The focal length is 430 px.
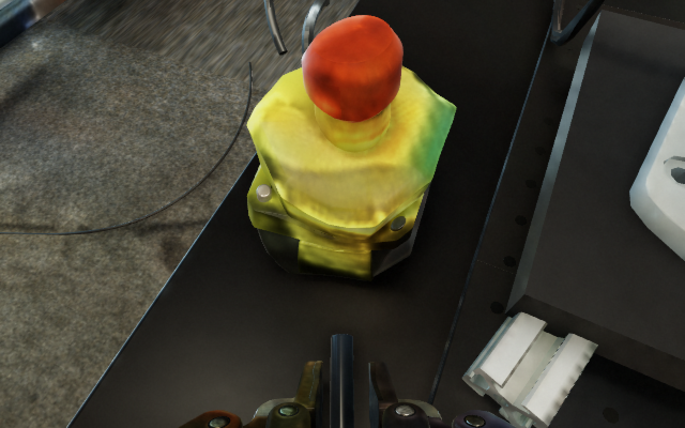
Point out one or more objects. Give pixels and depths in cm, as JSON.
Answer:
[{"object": "stop button", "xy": [316, 214], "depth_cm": 16.4}]

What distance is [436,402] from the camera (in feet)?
0.56

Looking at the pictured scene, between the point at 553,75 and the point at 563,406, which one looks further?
the point at 553,75

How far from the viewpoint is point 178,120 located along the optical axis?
131.1 centimetres

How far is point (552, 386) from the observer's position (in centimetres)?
14.6

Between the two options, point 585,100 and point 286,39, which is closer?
point 585,100

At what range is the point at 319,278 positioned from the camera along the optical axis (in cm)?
21.3

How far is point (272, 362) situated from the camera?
0.628 ft

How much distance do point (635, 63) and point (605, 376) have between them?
15.3 centimetres

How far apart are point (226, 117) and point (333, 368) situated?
4.086ft

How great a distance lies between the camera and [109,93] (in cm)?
137.2

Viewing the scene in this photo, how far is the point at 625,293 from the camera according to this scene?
150mm

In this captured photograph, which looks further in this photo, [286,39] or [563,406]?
[286,39]

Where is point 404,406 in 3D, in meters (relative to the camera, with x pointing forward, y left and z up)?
(0.122, -0.018, -0.055)

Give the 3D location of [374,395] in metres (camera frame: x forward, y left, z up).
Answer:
(0.140, -0.010, -0.059)

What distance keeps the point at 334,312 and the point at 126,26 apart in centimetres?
172.9

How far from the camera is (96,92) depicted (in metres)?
1.38

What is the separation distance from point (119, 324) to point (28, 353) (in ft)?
0.63
